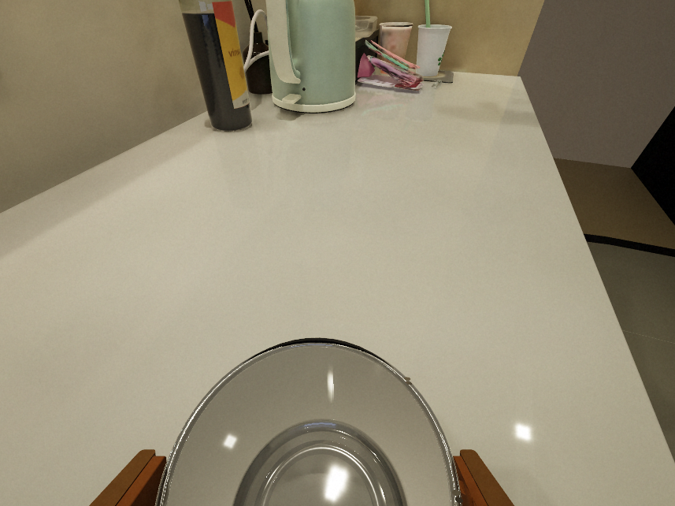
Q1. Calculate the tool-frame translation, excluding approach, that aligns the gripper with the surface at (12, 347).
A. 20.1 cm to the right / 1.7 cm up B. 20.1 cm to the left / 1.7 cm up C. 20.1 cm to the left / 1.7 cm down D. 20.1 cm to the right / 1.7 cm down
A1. C.

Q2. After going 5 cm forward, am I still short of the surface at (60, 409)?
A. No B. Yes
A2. B.

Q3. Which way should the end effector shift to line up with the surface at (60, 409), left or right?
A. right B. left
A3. B.

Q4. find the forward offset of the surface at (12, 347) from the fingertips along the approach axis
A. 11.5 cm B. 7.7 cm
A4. A.

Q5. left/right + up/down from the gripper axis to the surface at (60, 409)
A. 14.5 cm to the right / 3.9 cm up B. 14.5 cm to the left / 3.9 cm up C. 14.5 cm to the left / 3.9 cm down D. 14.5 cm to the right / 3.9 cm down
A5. C.

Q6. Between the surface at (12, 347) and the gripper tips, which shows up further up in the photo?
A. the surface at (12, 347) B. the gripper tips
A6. A.

